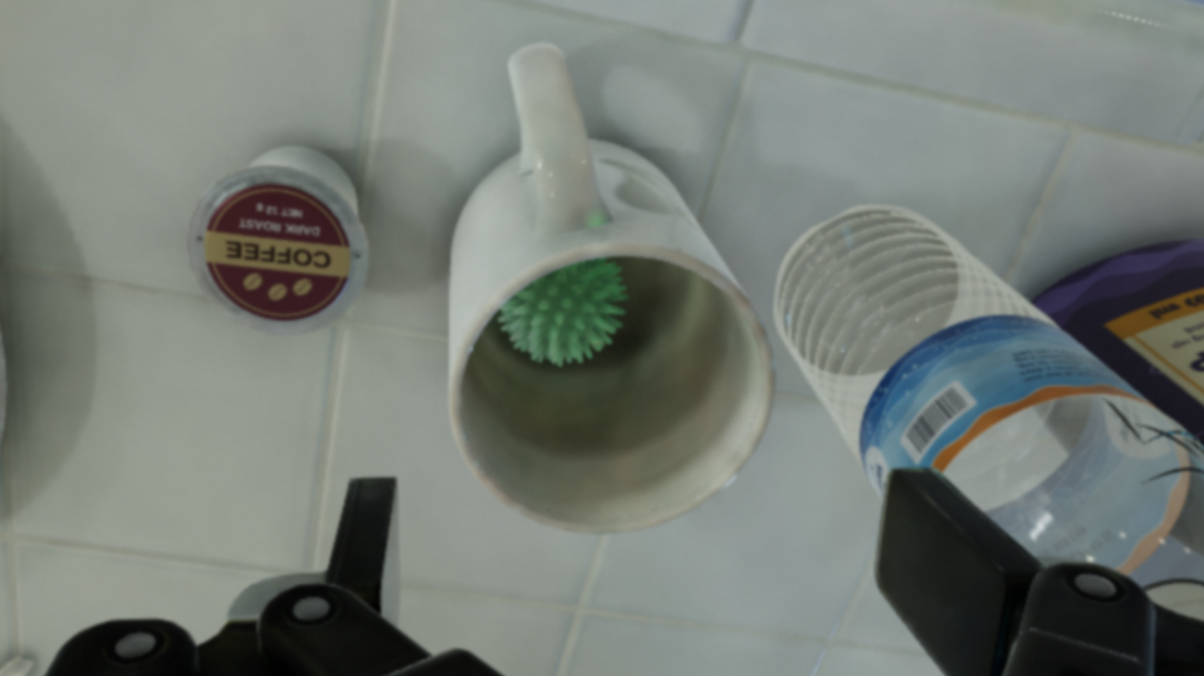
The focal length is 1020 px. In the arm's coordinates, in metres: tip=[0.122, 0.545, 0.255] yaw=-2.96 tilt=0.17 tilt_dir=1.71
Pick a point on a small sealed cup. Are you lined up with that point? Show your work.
Small sealed cup: pixel (297, 277)
Spot straight below the gripper: (550, 190)
Error right in the picture ≈ -0.076 m
Error up in the picture ≈ -0.013 m
Picture right, in the arm's axes = (cos(yaw), sin(yaw)) = (cos(-2.96), sin(-2.96)) = (-0.984, -0.181)
Picture up, in the arm's axes = (-sin(yaw), cos(yaw)) = (0.181, -0.984)
Move = error right × picture right + error up × picture up = -0.076 × (-0.984, -0.181) + (-0.013) × (0.181, -0.984) = (0.072, 0.027) m
Target = tip + move = (0.122, 0.545) + (0.072, 0.027) = (0.194, 0.572) m
Length of the move = √(0.072² + 0.027²) = 0.077 m
Lined up (within 0.02 m)? 0.077 ≥ 0.02, so no
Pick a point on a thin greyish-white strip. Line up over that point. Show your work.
Thin greyish-white strip: pixel (11, 671)
Spot straight below the gripper: (550, 190)
Error right in the picture ≈ -0.212 m
Error up in the picture ≈ -0.199 m
Picture right, in the arm's axes = (cos(yaw), sin(yaw)) = (cos(-2.96), sin(-2.96)) = (-0.984, -0.181)
Picture up, in the arm's axes = (-sin(yaw), cos(yaw)) = (0.181, -0.984)
Move = error right × picture right + error up × picture up = -0.212 × (-0.984, -0.181) + (-0.199) × (0.181, -0.984) = (0.173, 0.234) m
Target = tip + move = (0.122, 0.545) + (0.173, 0.234) = (0.295, 0.779) m
Length of the move = √(0.173² + 0.234²) = 0.291 m
Already lined up (within 0.02 m)? 0.291 ≥ 0.02, so no
